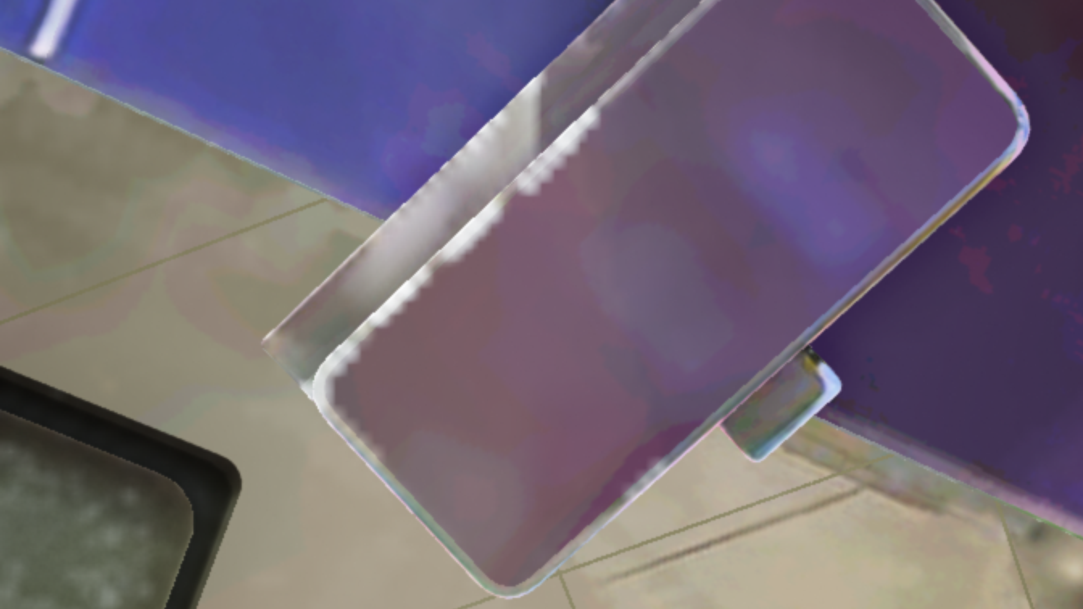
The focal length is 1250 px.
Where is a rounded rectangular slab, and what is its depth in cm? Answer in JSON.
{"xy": [542, 245], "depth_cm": 28.5}
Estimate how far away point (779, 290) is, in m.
0.28
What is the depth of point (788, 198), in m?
0.28
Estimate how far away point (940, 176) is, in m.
0.28
